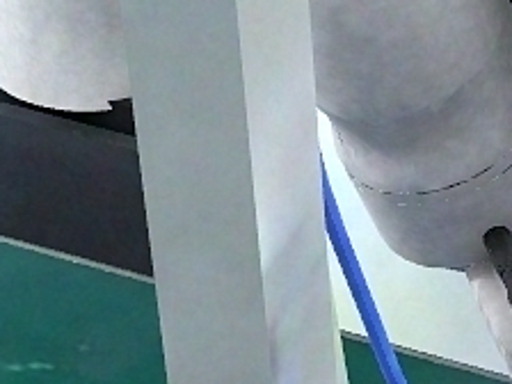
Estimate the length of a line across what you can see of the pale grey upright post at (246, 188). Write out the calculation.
True size ≈ 6.4 cm
Opposite edges: (144, 200), (322, 180)
Apparent size = √((322 − 144)² + (200 − 180)²) = 179 px
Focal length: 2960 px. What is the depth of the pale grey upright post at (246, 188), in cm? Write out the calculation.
Distance = focal length × true size / apparent size = 2960 × 6.4 / 179 = 105.8 cm
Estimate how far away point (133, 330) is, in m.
1.49
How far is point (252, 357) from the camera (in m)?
1.01
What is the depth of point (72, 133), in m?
1.61
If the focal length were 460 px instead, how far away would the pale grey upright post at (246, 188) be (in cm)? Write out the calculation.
Distance = focal length × true size / apparent size = 460 × 6.4 / 179 = 16.4 cm
